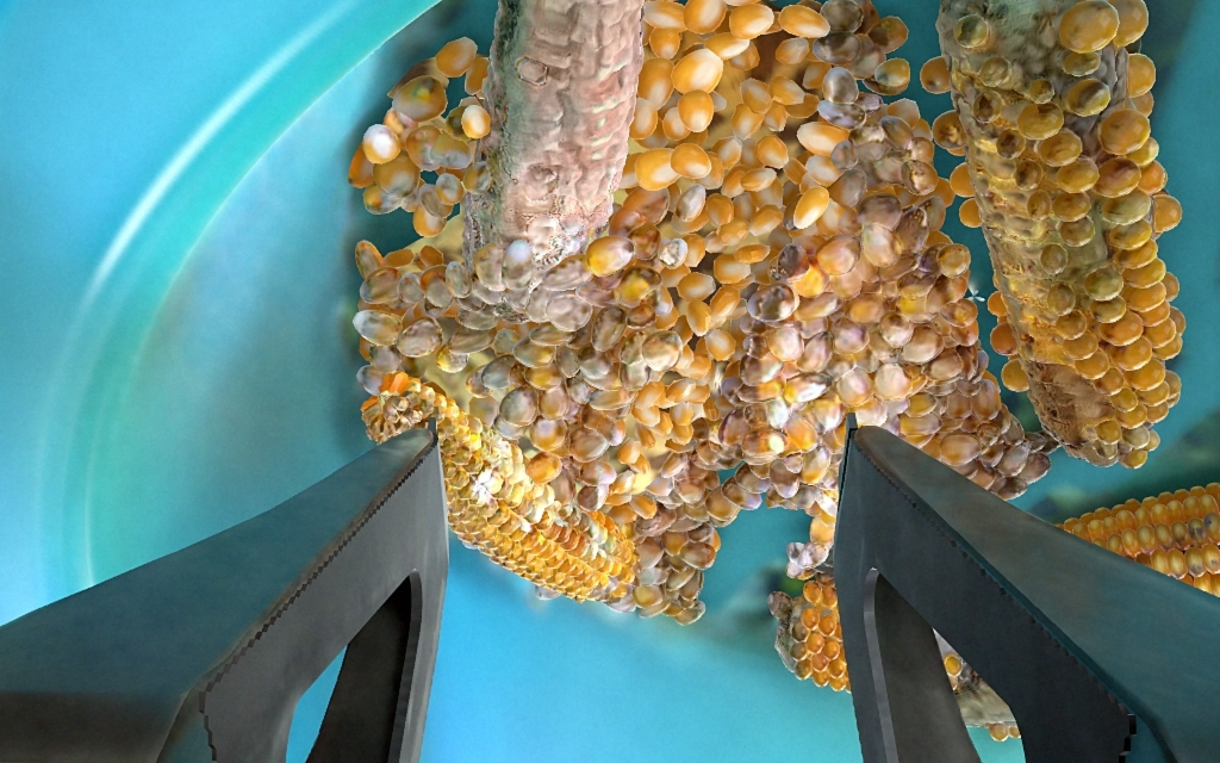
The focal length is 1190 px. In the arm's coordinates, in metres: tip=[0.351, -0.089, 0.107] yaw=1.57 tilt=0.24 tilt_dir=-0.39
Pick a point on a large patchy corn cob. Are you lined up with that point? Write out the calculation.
Large patchy corn cob: at (1083, 323)
Where the gripper would land: above the image
Offset right in the image ~ 0.090 m
Offset up in the image ~ -0.068 m
Image right, in the arm's axes = (cos(yaw), sin(yaw)) = (cos(1.57), sin(1.57)) = (0.001, 1.000)
Image up, in the arm's axes = (-sin(yaw), cos(yaw)) = (-1.000, 0.001)
Move = offset right * image right + offset up * image up = 0.090 * (0.001, 1.000) + (-0.068) * (-1.000, 0.001) = (0.068, 0.090) m
New position = tip + move = (0.351, -0.089) + (0.068, 0.090) = (0.419, 0.001) m
Length of the move = sqrt(0.068**2 + 0.090**2) = 0.113 m
Lined up (within 0.02 m)? 0.113 >= 0.02, so no
